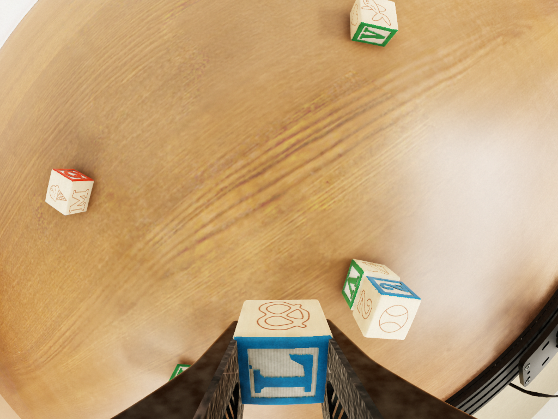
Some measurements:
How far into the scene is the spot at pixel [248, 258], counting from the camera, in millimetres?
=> 195 millimetres
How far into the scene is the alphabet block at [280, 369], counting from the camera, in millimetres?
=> 72 millimetres
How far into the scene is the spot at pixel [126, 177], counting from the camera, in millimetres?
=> 188 millimetres
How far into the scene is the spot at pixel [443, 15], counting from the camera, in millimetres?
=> 170 millimetres
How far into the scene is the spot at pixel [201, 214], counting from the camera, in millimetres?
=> 191 millimetres
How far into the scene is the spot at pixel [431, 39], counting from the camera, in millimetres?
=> 174 millimetres
